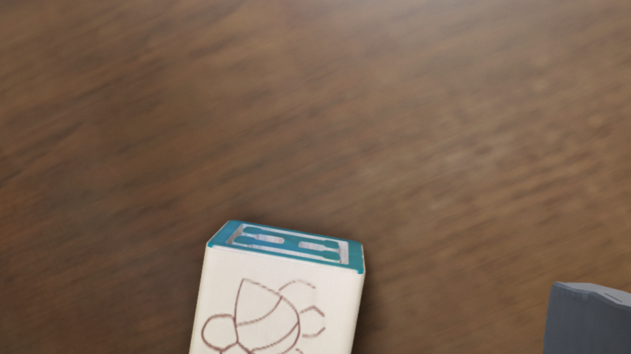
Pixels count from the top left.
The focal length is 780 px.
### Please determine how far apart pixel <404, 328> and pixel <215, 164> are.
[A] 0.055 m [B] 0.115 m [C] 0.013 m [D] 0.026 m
A

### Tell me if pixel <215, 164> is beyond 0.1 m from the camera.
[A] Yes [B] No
A

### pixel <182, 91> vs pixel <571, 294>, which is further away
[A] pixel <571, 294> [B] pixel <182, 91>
B

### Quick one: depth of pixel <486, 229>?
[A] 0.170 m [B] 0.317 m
A

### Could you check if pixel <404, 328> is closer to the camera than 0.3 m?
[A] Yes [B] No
A

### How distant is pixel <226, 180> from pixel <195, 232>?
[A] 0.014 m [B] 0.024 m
A

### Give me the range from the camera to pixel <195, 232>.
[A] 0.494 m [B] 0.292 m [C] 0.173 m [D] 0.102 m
C

